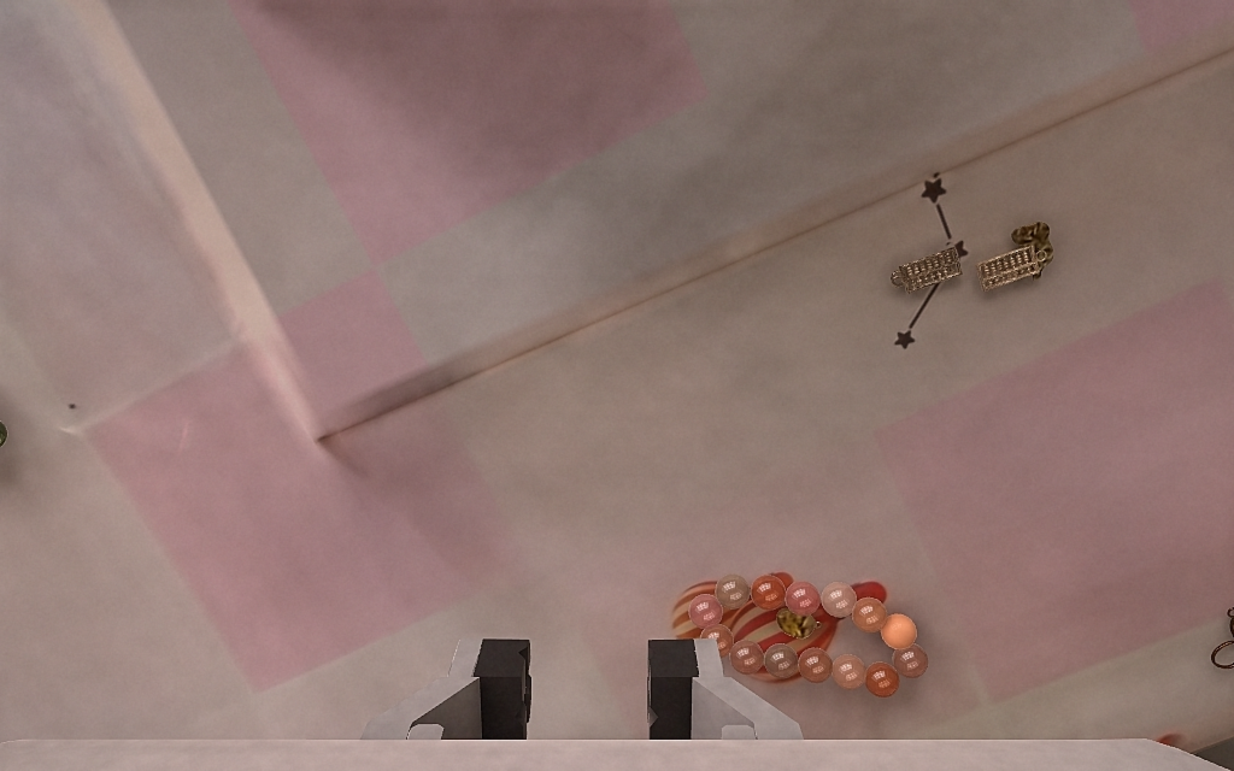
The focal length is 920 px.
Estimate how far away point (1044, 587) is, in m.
0.276
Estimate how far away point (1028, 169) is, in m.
0.246
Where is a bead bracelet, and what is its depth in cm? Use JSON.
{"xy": [868, 618], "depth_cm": 27.0}
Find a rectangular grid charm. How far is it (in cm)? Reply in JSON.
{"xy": [905, 282], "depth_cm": 25.2}
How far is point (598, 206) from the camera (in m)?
0.253
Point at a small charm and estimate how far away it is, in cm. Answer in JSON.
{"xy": [1024, 239], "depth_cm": 24.9}
